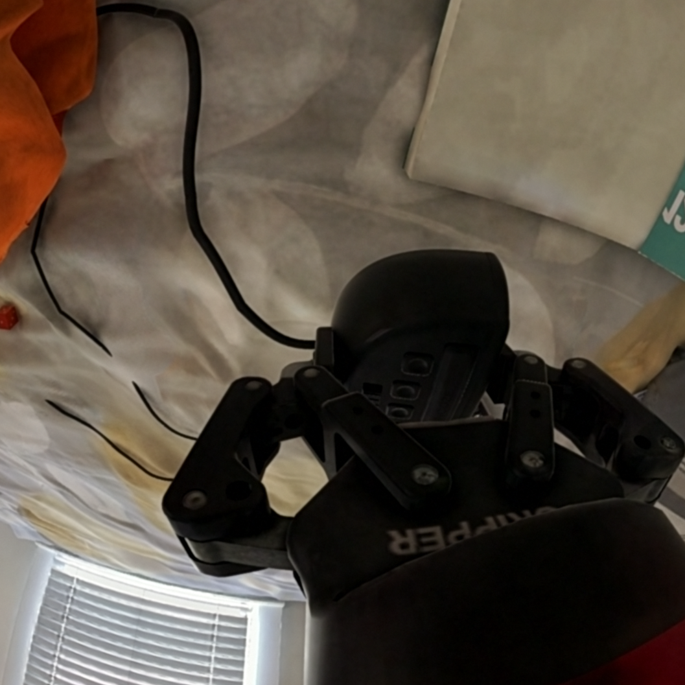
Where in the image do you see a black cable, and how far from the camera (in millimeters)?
(190,164), 114 millimeters

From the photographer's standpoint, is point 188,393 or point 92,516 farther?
point 92,516

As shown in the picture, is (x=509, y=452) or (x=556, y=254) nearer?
(x=509, y=452)

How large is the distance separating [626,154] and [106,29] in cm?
26.5

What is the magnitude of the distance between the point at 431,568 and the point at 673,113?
23.6 centimetres

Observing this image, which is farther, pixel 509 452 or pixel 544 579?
pixel 509 452

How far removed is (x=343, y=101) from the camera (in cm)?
14.4

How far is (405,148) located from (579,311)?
179 millimetres

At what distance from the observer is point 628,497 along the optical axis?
0.072 m

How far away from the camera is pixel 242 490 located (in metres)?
0.078

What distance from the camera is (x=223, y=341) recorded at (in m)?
0.247

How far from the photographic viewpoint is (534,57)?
0.353 feet

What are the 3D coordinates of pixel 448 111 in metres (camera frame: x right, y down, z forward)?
(0.045, -0.096, 0.129)

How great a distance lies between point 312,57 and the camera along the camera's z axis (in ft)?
0.418

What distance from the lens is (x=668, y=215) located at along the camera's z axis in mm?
157

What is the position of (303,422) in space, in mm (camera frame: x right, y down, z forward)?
(-13, 27, 119)

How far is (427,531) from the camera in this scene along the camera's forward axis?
0.066 meters

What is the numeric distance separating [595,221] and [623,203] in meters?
0.022
